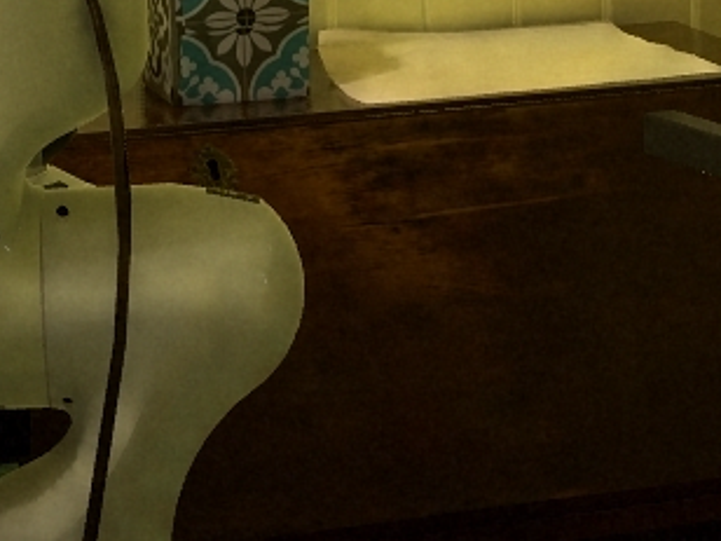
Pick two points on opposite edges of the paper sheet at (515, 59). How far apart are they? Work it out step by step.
Actual span ≈ 30.2 cm
Endpoints: (325, 66), (694, 54)
Apparent span = √((694 − 325)² + (66 − 54)²) = 369 px
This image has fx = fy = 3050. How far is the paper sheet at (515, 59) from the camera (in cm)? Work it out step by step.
Depth = focal length × actual span / apparent span = 3050 × 30.2 / 369 = 249.6 cm
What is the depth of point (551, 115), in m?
2.33
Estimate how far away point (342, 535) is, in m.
2.09
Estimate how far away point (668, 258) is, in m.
2.28
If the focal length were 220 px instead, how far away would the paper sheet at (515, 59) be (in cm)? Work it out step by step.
Depth = focal length × actual span / apparent span = 220 × 30.2 / 369 = 18.0 cm
